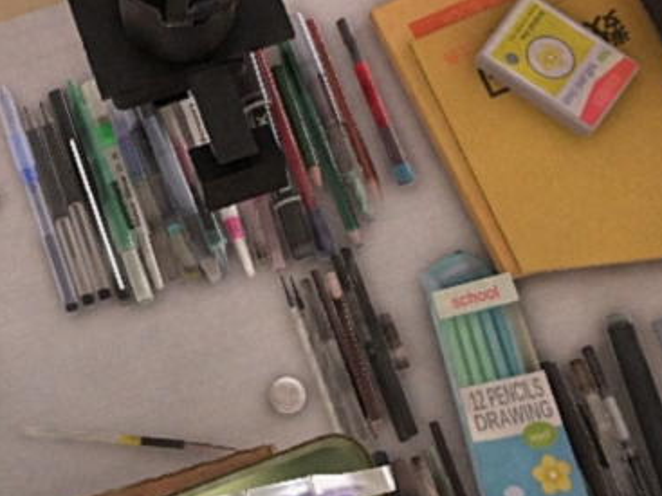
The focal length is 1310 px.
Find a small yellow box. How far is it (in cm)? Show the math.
Position in the image: (560, 69)
Endpoints: (497, 25), (613, 102)
Size in the image = sqrt((613 - 497)^2 + (102 - 25)^2) = 139 px
Physical size ≈ 7.6 cm
Distance from the camera = focal length * physical size / size in the image = 1310 * 7.6 / 139 = 71.6 cm
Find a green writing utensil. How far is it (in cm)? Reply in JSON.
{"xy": [350, 224], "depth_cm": 73.0}
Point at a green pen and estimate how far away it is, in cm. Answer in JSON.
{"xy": [94, 152], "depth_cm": 74.1}
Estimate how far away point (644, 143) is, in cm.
72.8
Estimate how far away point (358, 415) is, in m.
0.707
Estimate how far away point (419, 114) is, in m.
0.747
